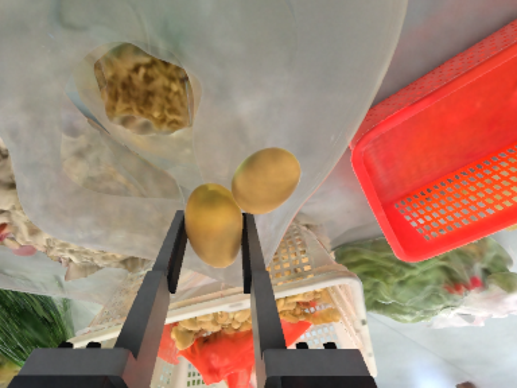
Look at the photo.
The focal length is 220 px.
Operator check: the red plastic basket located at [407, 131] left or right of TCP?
right
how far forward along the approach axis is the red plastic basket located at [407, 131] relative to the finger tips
22.0 cm
